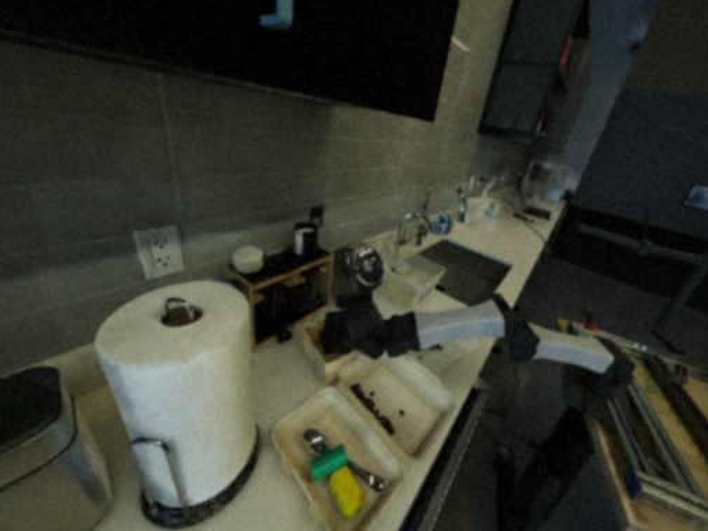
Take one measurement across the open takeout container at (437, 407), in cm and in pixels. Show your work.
Real span: about 22.5 cm
Edge pixels: (318, 393), (404, 479)
Apparent span = sqrt((404 - 318)^2 + (479 - 393)^2) = 122 px
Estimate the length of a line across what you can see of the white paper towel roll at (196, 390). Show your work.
Real span: about 31.2 cm
Edge pixels: (156, 289), (232, 480)
Apparent span = sqrt((232 - 156)^2 + (480 - 289)^2) = 206 px
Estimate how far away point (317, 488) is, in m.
0.449
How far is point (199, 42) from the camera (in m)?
0.230
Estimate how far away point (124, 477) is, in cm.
42.3
